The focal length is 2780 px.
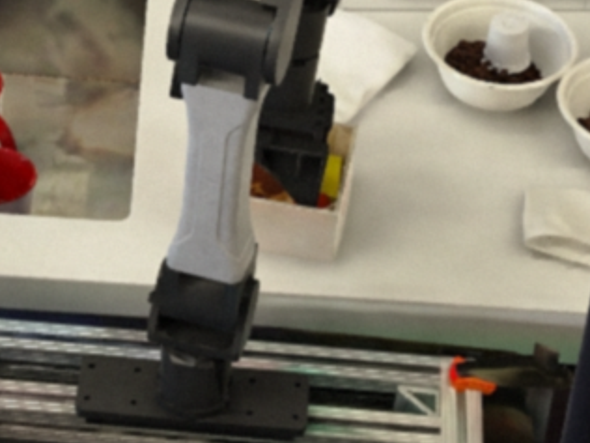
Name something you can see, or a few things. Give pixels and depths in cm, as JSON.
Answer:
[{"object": "white bowl", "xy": [561, 45], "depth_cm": 276.8}]

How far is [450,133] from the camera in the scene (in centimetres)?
271.5

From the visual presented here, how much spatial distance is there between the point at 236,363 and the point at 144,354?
0.266 feet

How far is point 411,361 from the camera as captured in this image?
2472 mm

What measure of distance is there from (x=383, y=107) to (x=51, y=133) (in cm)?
39.5

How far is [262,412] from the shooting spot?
2392 mm

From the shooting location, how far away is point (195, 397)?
236.6 cm

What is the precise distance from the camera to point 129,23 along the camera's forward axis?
9.660 feet

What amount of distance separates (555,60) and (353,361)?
0.464m

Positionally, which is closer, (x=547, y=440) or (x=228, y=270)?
(x=228, y=270)

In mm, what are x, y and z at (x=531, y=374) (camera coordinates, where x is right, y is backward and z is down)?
(208, -2440, 135)

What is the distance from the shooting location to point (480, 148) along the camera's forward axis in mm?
2701

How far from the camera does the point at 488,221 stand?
2.620m

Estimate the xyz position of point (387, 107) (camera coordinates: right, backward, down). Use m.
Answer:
(0.091, -2.737, -0.112)

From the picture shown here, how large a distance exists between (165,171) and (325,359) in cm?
28.3

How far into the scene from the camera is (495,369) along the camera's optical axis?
243.7cm
